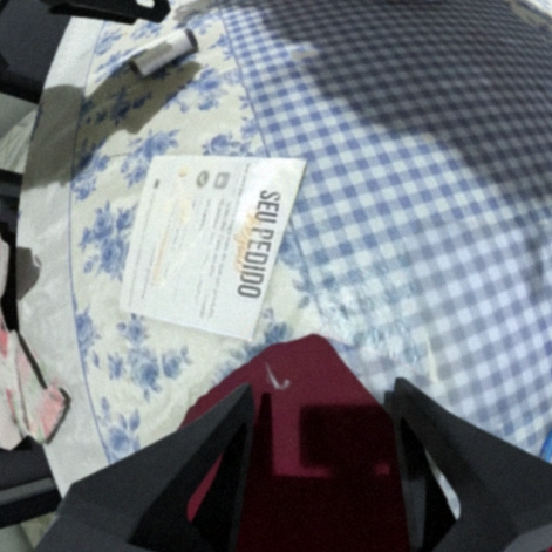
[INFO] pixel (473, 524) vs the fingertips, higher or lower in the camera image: lower
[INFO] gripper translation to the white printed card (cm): 7.7 left, 4.7 up and 8.0 forward
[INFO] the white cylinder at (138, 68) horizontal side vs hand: left
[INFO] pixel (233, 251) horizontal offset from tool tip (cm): 4.7 left
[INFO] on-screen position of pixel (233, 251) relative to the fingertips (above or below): above
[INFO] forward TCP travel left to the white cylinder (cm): 15.2
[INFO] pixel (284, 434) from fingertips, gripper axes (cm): 1.7 left, 3.3 down and 0.8 forward
